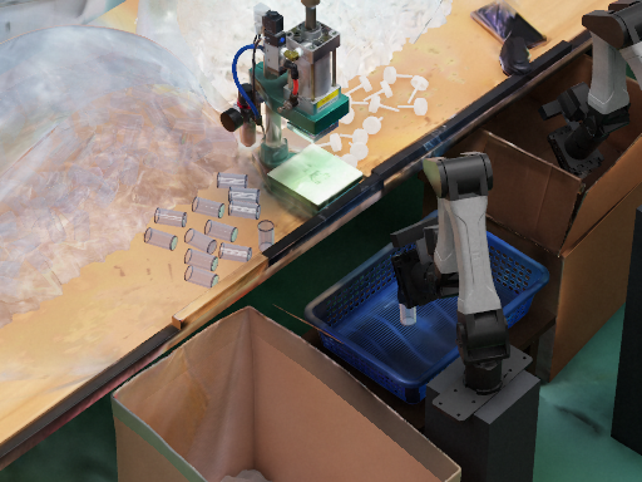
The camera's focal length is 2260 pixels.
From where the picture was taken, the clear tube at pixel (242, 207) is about 13.7 ft away.
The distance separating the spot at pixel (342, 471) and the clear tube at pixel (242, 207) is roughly 1.7 ft.
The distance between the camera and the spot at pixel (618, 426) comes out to 15.1 ft.
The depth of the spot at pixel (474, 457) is 12.8 ft.
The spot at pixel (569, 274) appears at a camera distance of 14.9 ft.
